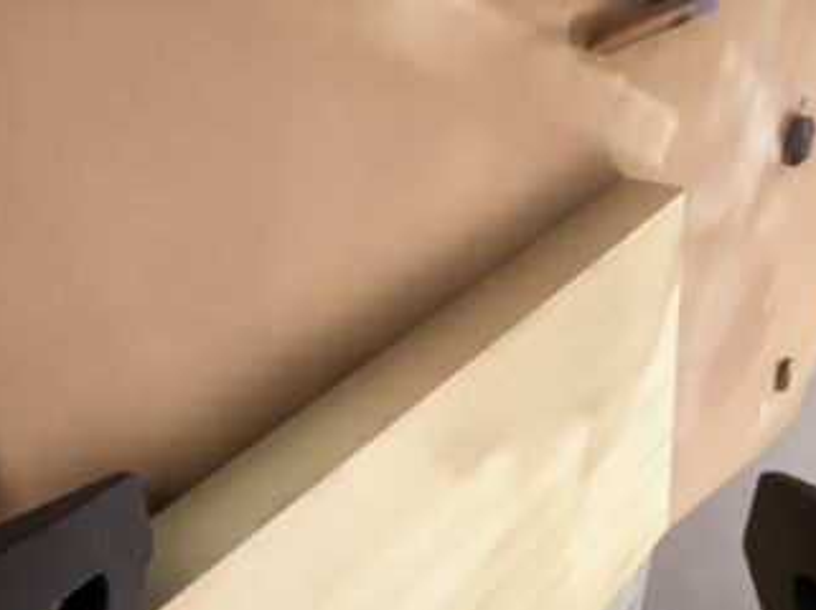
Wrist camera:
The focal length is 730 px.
1. how much sideways and how much vertical for the gripper to target the spot at column 537, row 275
[A] left: 2.2 cm / up: 0.8 cm
[B] right: 2.2 cm / up: 0.8 cm
[B] right: 2.2 cm / up: 0.8 cm
2. how much sideways and how much vertical for the gripper to target the spot at column 476, row 263
Report lengths in cm.
Right: 0.8 cm / up: 1.1 cm.
3. how much sideways and how much vertical for the gripper to target the spot at column 169, row 158
[A] left: 4.1 cm / up: 4.5 cm
[B] right: 4.1 cm / down: 4.5 cm
[C] right: 4.1 cm / up: 4.5 cm
[D] left: 4.1 cm / down: 4.5 cm
[A] left: 4.1 cm / up: 4.5 cm
4. How far is it, along the gripper's heading, from the fingertips to the spot at column 476, row 263?
[A] 47.9 cm
[B] 13.7 cm
[C] 7.3 cm
[D] 25.6 cm
[C] 7.3 cm
